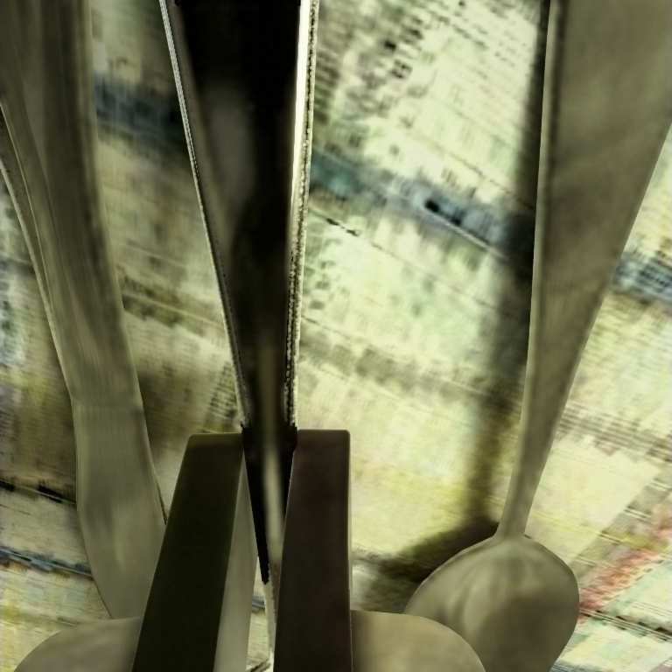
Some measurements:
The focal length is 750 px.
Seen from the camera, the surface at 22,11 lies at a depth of 2.9 inches.
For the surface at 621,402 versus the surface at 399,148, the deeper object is the surface at 621,402.
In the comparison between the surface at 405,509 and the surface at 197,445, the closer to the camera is the surface at 197,445.
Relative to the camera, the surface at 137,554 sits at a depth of 5.8 inches.
